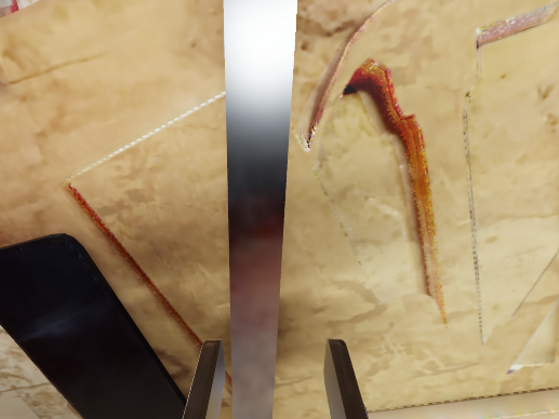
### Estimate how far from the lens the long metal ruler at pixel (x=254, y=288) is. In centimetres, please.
About 14.1 cm.

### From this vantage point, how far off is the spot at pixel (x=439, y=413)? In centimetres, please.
Roughly 18.4 cm from the viewpoint.

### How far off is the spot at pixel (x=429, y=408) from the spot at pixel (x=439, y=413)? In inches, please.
0.2 in or so.

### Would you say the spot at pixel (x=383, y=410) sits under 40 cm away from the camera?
Yes.

